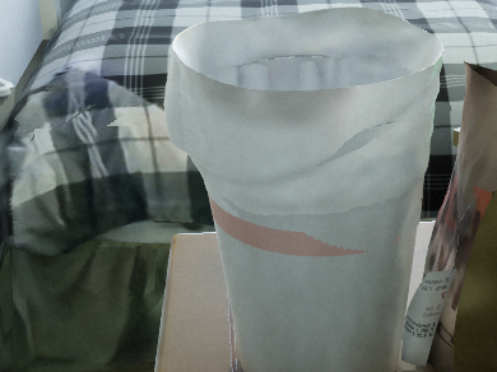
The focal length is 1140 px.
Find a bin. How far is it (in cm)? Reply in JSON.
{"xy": [314, 128], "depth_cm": 92.8}
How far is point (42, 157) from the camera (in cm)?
242.1
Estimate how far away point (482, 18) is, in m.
2.840
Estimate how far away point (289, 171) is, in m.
0.948
